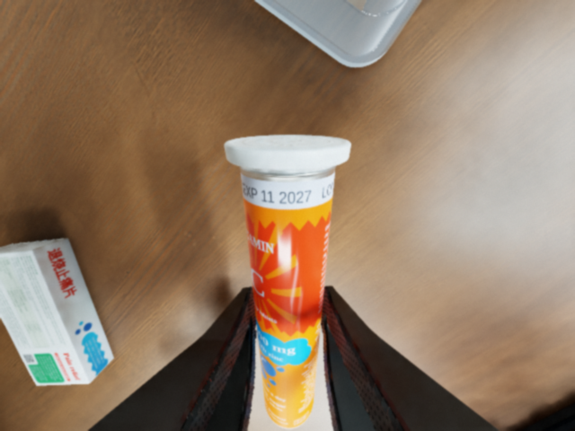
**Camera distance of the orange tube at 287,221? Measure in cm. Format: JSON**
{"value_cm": 5.4}

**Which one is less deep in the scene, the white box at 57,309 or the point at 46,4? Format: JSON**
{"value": "point at 46,4"}

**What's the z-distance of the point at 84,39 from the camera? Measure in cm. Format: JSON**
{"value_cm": 13.5}

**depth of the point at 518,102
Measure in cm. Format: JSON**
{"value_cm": 13.1}

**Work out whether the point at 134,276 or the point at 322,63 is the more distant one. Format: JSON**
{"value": "point at 134,276"}

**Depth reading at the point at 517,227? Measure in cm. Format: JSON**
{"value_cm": 15.0}

